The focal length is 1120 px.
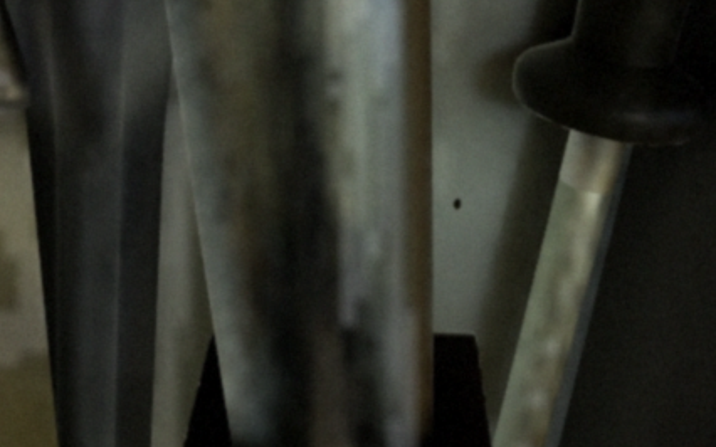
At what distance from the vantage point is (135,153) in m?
0.183

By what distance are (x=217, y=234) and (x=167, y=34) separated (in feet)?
0.284

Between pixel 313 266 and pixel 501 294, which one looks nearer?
pixel 313 266

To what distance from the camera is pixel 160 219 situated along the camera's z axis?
195 millimetres

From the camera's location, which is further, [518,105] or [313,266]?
[518,105]

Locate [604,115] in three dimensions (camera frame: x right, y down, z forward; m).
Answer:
(0.037, -0.016, 0.167)

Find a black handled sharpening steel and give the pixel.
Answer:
(632,37)

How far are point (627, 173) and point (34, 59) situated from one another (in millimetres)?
108

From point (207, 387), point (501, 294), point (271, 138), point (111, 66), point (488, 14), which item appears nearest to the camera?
point (271, 138)

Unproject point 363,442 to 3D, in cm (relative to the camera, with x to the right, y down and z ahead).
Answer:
(0.1, 2.0, 10.2)

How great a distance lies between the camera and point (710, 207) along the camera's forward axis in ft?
0.623

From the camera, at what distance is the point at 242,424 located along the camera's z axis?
0.105 metres

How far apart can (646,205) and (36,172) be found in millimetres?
107

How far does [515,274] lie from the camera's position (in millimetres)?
215

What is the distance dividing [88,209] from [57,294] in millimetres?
19

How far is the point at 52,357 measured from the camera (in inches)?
7.77

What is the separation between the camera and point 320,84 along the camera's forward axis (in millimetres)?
85

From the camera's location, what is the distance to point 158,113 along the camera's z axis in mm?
183
